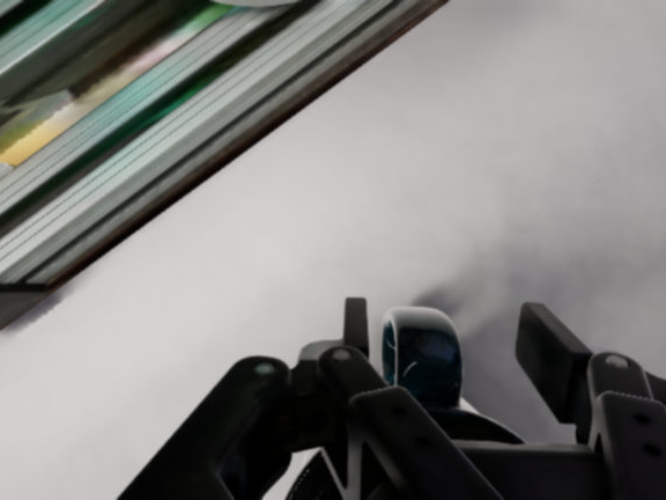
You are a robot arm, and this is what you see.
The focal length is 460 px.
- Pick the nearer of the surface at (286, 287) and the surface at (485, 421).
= surface at (485, 421)
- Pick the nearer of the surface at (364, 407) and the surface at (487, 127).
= surface at (364, 407)
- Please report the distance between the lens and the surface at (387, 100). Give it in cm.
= 25.6
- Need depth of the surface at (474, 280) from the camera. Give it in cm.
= 24.8
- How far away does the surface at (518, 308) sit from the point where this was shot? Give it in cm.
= 24.6
